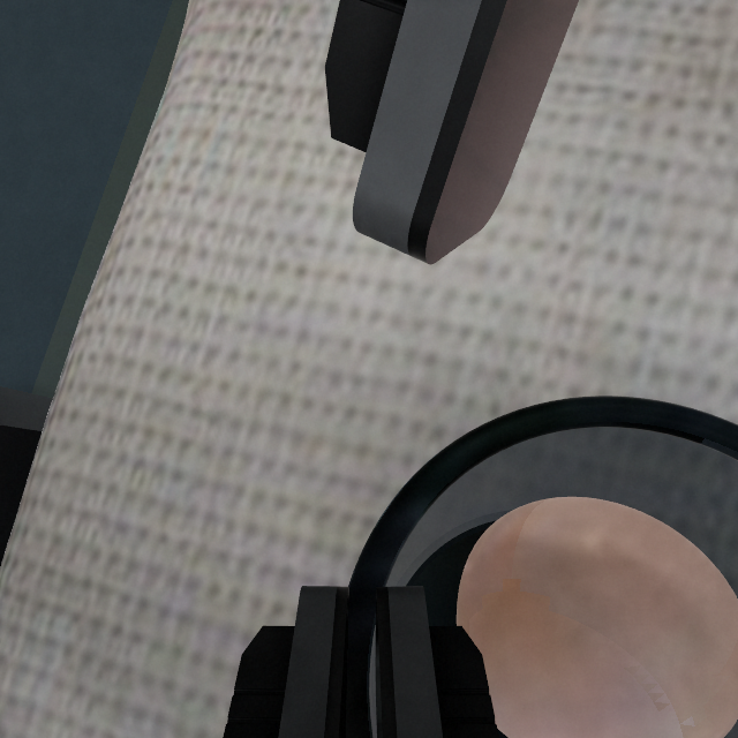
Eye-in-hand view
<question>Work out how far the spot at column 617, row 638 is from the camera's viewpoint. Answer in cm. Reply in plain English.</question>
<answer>In camera coordinates, the spot at column 617, row 638 has a depth of 13.2 centimeters.</answer>
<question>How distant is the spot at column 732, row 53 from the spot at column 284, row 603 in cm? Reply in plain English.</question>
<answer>The estimated distance from the spot at column 732, row 53 to the spot at column 284, row 603 is 24.5 centimeters.</answer>
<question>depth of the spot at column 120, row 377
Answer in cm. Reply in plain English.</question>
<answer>In camera coordinates, the spot at column 120, row 377 has a depth of 27.1 centimeters.</answer>
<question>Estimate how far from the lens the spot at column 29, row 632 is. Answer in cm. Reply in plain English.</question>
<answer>Measured from the camera, the spot at column 29, row 632 is 26.0 centimeters away.</answer>
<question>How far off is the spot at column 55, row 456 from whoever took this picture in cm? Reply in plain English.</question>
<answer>From the viewpoint of this photo, the spot at column 55, row 456 is 27.2 centimeters away.</answer>
